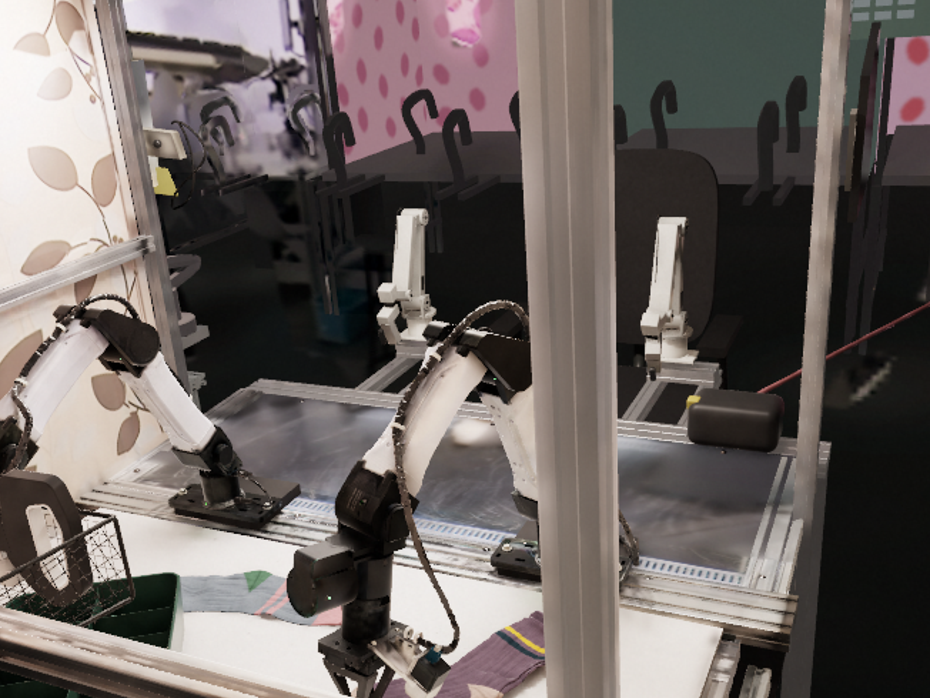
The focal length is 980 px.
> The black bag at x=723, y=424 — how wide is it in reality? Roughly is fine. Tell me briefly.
The black bag at x=723, y=424 is roughly 0.1 metres across.
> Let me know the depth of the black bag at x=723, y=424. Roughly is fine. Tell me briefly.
From the viewpoint of this photo, the black bag at x=723, y=424 is 1.8 metres away.
